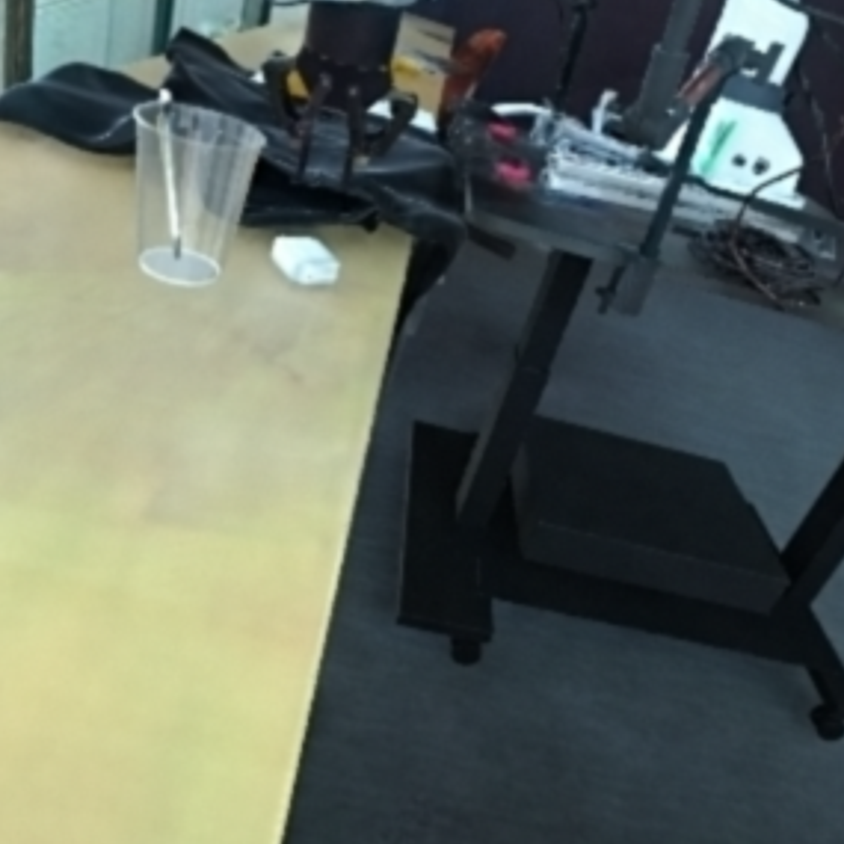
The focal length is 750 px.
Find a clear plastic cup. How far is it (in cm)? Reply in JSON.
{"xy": [208, 158], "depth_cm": 50.2}
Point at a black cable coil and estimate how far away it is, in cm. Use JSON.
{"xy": [786, 268], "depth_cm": 83.0}
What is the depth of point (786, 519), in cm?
191.6
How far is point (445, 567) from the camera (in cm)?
125.5
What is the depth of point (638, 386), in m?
2.353
